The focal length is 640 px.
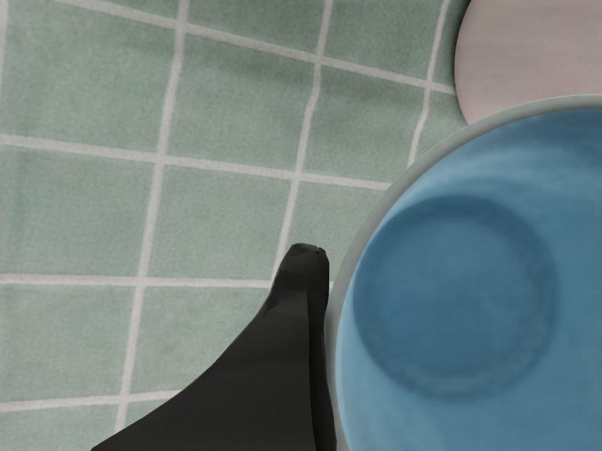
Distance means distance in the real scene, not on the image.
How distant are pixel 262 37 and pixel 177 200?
56mm

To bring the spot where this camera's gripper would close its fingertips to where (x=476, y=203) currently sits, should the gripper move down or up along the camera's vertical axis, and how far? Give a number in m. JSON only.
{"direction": "up", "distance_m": 0.020}

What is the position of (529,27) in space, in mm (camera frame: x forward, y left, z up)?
(208, -74, 64)

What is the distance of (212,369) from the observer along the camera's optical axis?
0.238 ft

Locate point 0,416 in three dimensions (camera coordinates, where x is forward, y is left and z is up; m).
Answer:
(0.188, 0.088, -0.056)

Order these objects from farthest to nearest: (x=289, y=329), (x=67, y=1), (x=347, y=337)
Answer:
(x=67, y=1)
(x=347, y=337)
(x=289, y=329)

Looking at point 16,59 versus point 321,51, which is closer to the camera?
point 16,59

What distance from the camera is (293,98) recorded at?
0.205 metres

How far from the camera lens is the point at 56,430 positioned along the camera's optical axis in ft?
0.648

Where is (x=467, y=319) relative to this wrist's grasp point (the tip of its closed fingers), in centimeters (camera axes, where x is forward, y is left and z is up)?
(5.0, -0.3, -1.1)

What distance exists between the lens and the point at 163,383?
0.211 meters

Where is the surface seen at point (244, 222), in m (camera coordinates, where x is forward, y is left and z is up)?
(0.210, 0.019, 0.001)

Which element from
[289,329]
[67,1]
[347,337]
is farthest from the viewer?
[67,1]

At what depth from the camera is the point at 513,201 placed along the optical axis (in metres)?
0.158

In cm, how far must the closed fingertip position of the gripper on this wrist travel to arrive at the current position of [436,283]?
5.0

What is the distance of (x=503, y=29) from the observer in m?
0.216

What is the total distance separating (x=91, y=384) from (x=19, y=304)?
0.035 meters

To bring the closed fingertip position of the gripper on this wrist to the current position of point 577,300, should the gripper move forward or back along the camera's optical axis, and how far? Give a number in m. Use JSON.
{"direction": "forward", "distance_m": 0.039}

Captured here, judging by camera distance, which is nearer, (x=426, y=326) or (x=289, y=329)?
(x=289, y=329)

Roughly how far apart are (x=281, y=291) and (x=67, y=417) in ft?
0.442

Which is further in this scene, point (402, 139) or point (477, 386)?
point (402, 139)

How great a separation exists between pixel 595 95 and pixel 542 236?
0.261 ft

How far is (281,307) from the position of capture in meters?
0.089

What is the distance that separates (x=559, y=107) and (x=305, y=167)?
130mm

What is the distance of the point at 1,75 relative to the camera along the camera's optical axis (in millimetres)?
162

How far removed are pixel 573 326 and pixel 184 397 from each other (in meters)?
0.122

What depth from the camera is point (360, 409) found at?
0.379 ft
